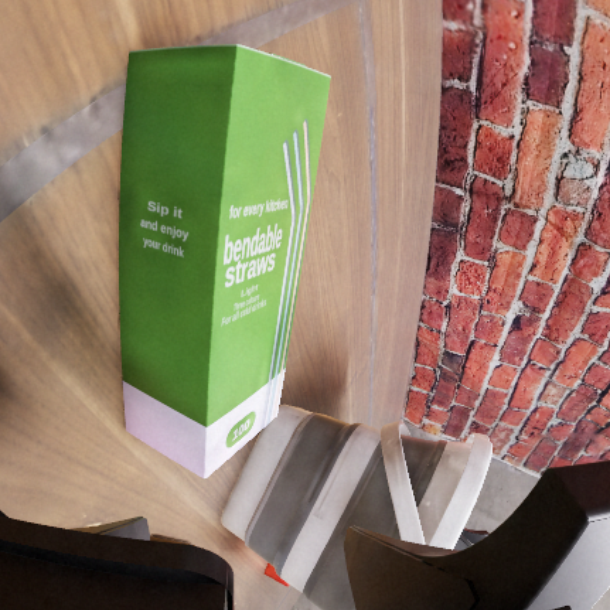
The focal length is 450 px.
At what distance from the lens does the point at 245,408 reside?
0.229 m

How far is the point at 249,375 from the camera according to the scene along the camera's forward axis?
0.222 metres

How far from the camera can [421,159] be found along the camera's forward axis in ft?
2.006

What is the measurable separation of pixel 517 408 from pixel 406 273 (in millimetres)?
592

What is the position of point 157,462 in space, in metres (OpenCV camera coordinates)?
(-0.098, 0.106, 0.277)

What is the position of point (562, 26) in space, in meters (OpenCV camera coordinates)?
(0.344, -0.366, 0.444)

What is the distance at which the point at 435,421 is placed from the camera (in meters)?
1.308

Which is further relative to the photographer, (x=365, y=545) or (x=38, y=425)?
(x=38, y=425)

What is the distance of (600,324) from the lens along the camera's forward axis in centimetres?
74.0

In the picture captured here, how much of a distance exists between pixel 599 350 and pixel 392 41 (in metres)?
0.730

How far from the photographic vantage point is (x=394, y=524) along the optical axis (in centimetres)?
32.1

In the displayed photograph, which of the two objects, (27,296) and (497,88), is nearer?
(27,296)

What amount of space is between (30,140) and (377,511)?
1.117 ft

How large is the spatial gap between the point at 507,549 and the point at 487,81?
65.6 centimetres

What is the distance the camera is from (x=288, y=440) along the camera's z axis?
397 millimetres

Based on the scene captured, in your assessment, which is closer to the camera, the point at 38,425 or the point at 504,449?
the point at 38,425

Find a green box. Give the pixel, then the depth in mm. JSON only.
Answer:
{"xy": [196, 331], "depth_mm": 185}

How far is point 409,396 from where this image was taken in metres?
1.279
